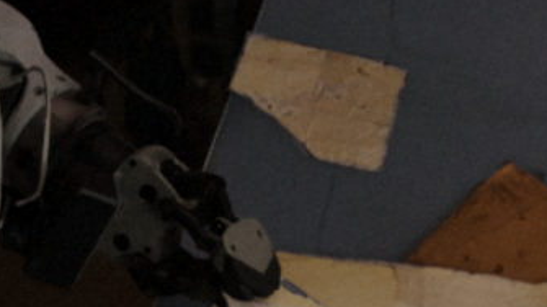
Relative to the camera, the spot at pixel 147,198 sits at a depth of 90 cm.
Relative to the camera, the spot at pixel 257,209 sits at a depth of 108 cm.
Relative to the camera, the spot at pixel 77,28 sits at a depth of 201 cm.
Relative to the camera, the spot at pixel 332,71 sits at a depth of 119 cm.
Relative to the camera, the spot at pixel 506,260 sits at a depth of 105 cm.
